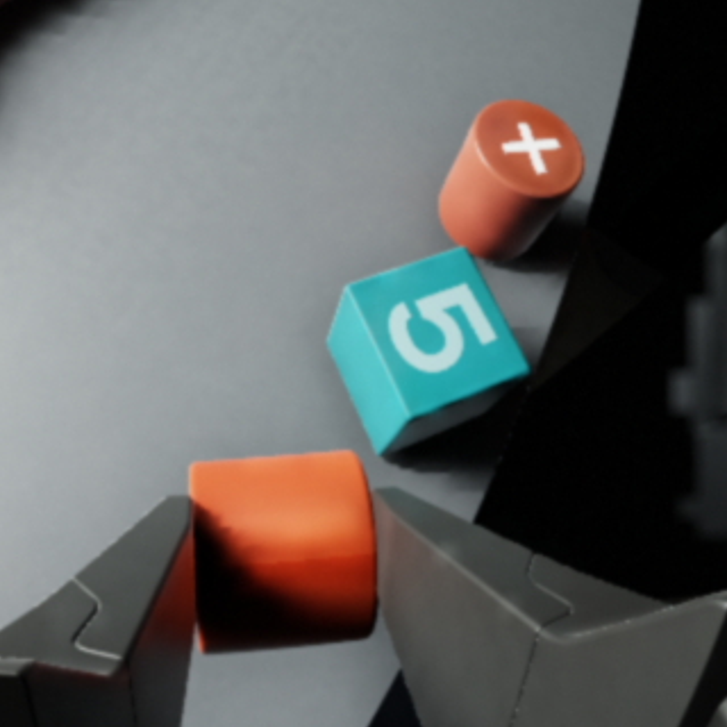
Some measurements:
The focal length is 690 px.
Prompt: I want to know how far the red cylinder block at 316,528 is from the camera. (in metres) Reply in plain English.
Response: Depth: 0.104m.

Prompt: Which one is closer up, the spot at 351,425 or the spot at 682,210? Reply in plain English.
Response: Closer: the spot at 351,425

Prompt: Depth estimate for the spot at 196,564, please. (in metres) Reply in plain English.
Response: It's about 0.098m away.

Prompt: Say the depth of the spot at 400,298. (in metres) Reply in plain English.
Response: The camera is 0.137m from the spot at 400,298.

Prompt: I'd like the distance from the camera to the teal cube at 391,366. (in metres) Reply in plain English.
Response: Somewhere near 0.132m.

